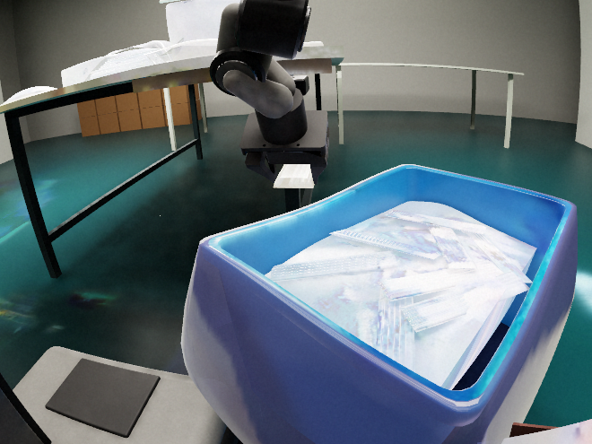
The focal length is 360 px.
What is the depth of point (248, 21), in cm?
27.6
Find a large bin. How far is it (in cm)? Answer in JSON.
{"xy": [238, 349], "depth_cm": 45.3}
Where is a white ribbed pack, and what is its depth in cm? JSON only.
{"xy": [292, 273], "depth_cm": 61.3}
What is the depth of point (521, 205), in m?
0.65
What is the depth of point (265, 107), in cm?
35.2
